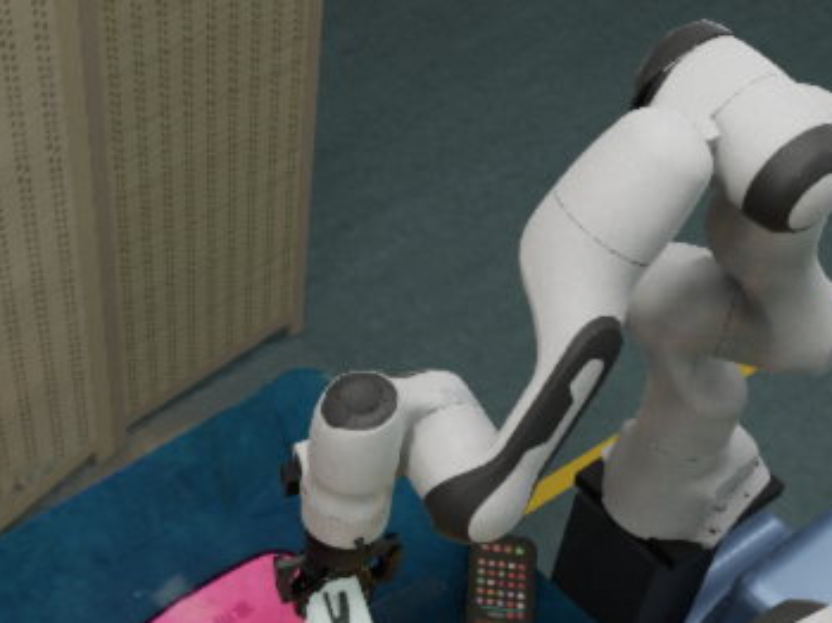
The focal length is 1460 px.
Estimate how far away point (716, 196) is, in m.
1.426
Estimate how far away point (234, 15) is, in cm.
232.2
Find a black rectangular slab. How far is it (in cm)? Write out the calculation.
Location: (505, 557)
Edge pixels: (463, 595), (534, 597)
Apparent size = √((534 - 463)² + (597 - 595)²) = 71 px
Actual size ≈ 8.4 cm
Depth = focal length × actual size / apparent size = 1460 × 8.4 / 71 = 172.7 cm
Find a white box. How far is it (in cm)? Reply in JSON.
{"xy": [326, 612], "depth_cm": 155.3}
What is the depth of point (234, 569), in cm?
174.6
